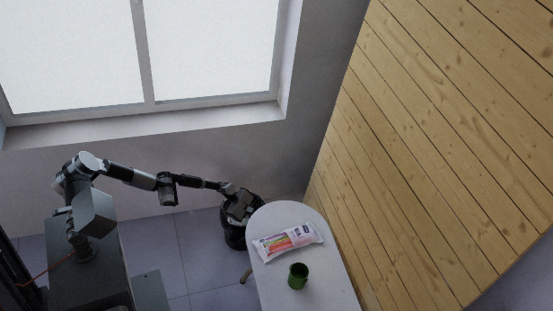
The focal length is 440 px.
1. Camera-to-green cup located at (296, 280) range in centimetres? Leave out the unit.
175
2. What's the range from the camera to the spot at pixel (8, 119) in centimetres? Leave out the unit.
195
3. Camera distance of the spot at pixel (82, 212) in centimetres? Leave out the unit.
105
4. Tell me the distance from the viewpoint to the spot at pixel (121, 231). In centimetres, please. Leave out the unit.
239
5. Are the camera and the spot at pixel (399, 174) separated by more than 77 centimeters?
yes
